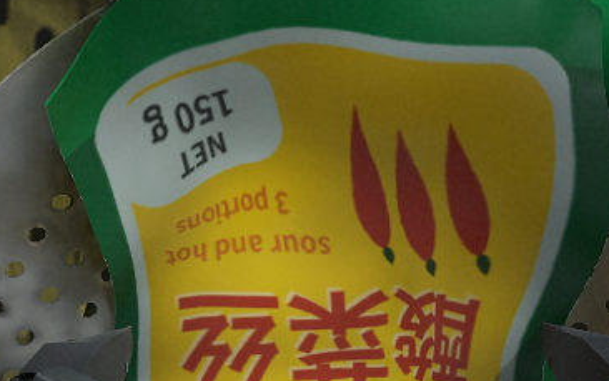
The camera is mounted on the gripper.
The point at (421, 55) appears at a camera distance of 0.21 m.
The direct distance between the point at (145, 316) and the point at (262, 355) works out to 0.03 m.
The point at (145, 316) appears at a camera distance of 0.25 m.
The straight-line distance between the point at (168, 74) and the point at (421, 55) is 0.06 m.
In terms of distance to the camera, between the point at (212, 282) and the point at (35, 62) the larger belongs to the point at (212, 282).
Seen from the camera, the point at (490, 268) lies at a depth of 0.22 m.
